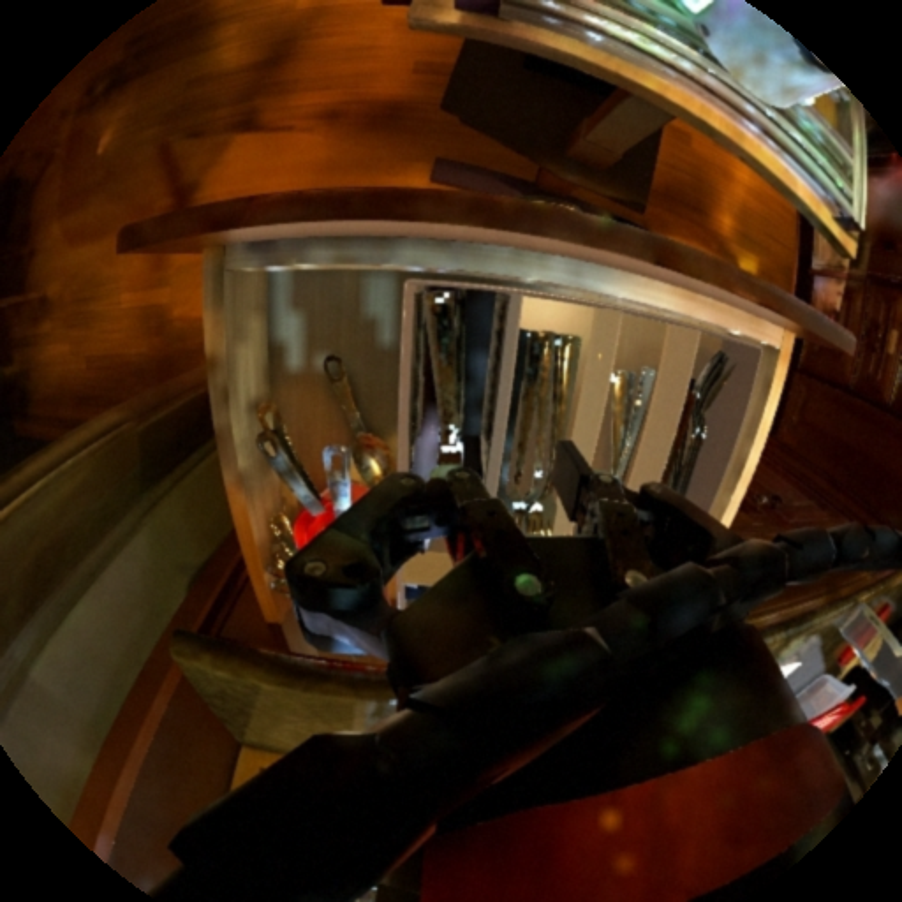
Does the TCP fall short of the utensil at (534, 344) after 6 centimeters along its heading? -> Yes.
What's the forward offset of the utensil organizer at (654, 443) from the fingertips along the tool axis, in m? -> About 0.108 meters along the axis.
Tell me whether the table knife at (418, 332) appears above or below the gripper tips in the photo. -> In the photo, the table knife at (418, 332) is above the gripper tips.
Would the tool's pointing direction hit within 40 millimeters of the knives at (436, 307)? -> No.
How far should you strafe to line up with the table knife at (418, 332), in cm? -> Something like 5.5 centimeters to the left.
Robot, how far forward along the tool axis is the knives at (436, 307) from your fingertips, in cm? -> Looks like 8.9 centimeters.
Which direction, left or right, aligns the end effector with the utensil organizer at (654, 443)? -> My answer: right.
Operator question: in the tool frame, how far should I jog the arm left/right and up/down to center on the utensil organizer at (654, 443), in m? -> Move the gripper 0.140 meters to the right and 0.037 meters down.
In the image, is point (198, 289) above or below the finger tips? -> Point (198, 289) appears above the finger tips in the image.
